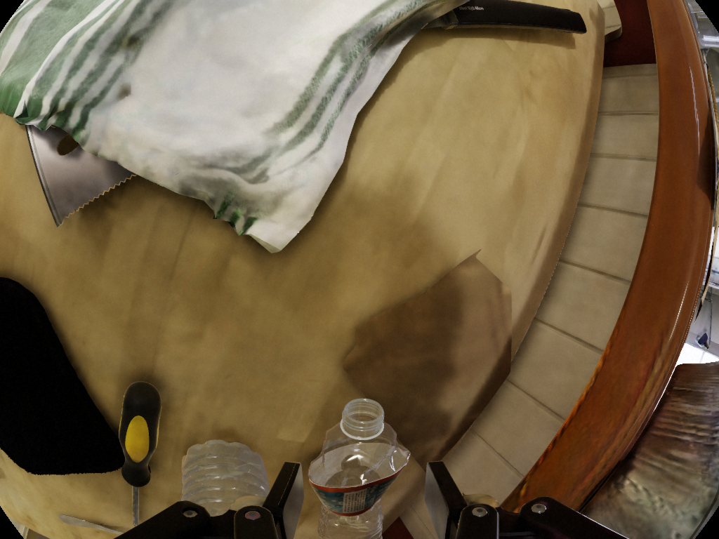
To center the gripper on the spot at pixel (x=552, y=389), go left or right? Right, as far as I can tell.
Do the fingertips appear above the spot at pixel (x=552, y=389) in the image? Nope.
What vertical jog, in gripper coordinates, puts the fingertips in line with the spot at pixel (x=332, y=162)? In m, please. Go 0.147 m up.
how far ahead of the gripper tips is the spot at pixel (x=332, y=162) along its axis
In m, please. Something like 0.012 m.
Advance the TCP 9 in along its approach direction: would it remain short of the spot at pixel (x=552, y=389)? Nope.
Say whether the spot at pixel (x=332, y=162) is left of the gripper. Yep.
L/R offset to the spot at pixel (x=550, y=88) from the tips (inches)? I'd say 7.2 in right.
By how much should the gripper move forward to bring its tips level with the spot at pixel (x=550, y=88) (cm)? I'd say 6.5 cm.
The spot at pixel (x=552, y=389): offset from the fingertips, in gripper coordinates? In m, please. Shift 0.215 m right, 0.024 m down and 0.163 m forward.
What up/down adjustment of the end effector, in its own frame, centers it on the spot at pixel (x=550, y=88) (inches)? The gripper should go 11.0 in up.
